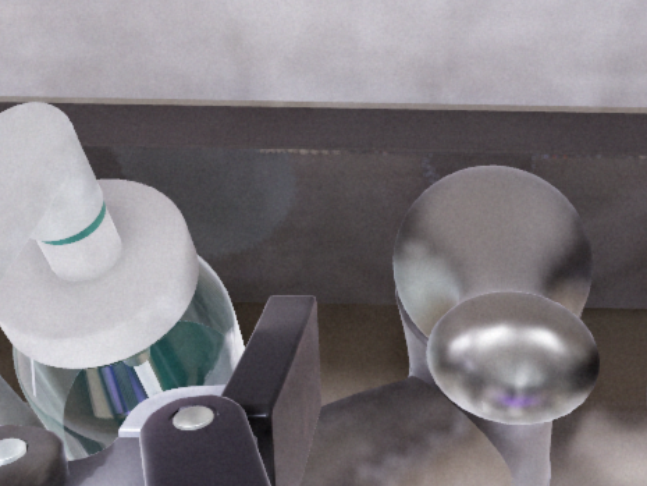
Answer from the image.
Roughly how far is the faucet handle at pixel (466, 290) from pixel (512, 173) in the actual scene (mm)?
58 millimeters
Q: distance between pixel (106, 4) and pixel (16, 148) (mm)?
81 millimeters
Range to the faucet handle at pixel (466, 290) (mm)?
165 millimeters
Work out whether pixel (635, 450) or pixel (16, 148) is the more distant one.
pixel (635, 450)
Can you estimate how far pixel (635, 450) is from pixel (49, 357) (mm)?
214 millimeters
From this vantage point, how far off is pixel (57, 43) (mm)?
317 millimeters
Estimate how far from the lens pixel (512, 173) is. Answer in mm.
214 millimeters
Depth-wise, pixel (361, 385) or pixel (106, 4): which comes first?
pixel (106, 4)
